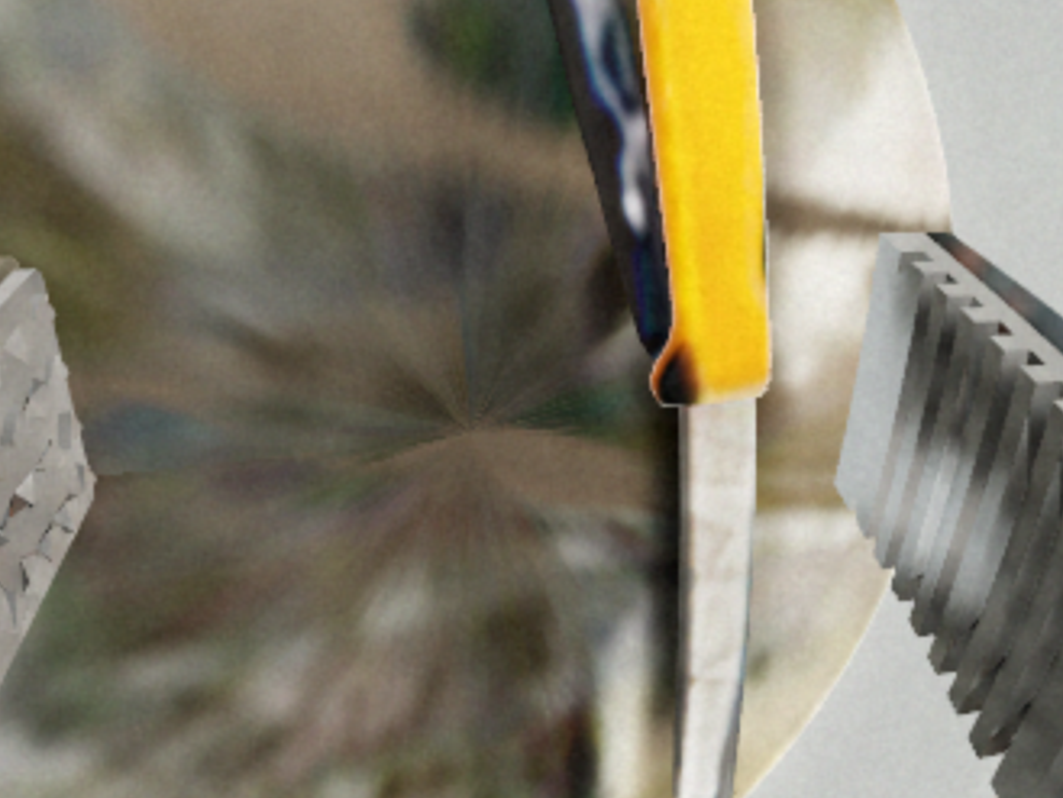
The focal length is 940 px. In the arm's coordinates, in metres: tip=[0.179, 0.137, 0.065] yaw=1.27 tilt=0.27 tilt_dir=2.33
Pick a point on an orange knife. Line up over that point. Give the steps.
Orange knife: pixel (689, 17)
Where the gripper would land: (421, 282)
Gap right in the picture ~ 0.039 m
Gap up in the picture ~ 0.034 m
Picture right, in the arm's axes = (cos(yaw), sin(yaw)) = (cos(1.27), sin(1.27)) = (0.296, 0.955)
Picture up, in the arm's axes = (-sin(yaw), cos(yaw)) = (-0.955, 0.296)
Move = gap right * picture right + gap up * picture up = 0.039 * (0.296, 0.955) + 0.034 * (-0.955, 0.296) = (-0.021, 0.047) m
Target = tip + move = (0.179, 0.137) + (-0.021, 0.047) = (0.158, 0.184) m
Length of the move = sqrt((-0.021)**2 + 0.047**2) = 0.051 m
Lined up already (within 0.02 m)? 0.051 >= 0.02, so no
